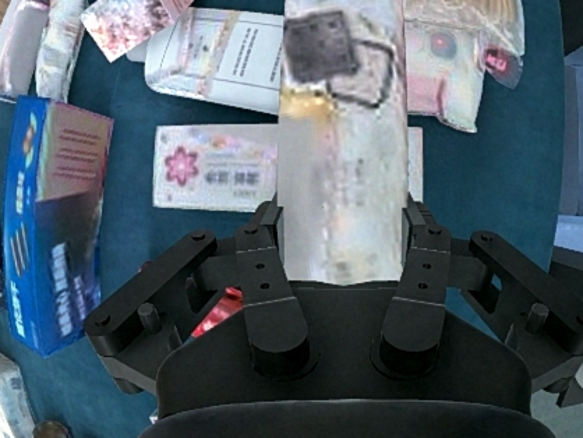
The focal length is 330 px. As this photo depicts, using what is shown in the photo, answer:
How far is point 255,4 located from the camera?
0.255 metres

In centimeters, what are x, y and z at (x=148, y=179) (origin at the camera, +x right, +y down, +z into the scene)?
(-13.1, -3.3, 28.3)

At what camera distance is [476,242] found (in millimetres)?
99

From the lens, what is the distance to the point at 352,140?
13.1 centimetres

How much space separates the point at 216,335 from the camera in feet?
0.244

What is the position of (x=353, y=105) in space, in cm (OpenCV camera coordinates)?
(2.5, -4.7, 12.9)

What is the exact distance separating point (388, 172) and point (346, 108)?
0.104 feet

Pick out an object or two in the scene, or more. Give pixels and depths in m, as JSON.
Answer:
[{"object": "white snack bag", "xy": [62, 41], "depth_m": 0.259}, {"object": "blue cookie box", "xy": [66, 228], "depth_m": 0.247}]

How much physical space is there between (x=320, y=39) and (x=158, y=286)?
0.376ft

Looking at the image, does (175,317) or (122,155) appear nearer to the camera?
(175,317)

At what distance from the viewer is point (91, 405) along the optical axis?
32.6 cm

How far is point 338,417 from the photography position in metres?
0.028

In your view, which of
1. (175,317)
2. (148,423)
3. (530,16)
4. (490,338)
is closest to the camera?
(490,338)

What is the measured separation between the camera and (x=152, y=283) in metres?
0.091

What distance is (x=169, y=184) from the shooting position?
0.231 m

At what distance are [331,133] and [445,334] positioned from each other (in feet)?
0.299

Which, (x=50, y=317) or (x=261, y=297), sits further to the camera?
(x=50, y=317)

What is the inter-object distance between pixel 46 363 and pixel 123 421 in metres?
0.130
